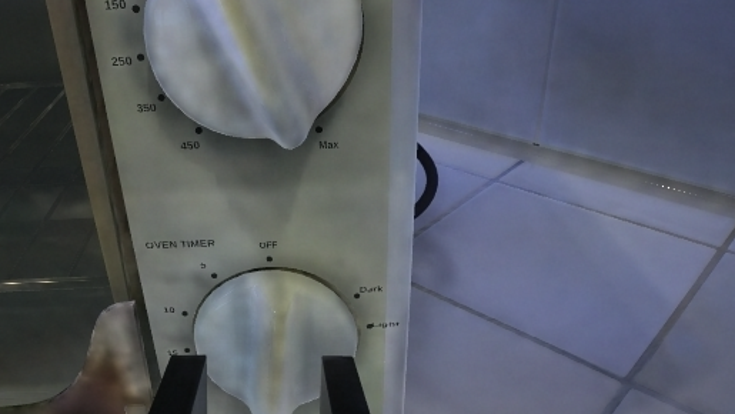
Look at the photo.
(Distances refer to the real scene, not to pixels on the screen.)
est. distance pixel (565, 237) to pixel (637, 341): 7.4 cm
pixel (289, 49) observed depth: 11.3 cm
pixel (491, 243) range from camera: 31.6 cm
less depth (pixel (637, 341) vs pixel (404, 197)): Pixel (404, 197)
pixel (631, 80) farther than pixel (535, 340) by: 9.5 cm
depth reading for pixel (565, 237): 32.2 cm
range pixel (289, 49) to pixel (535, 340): 18.1 cm
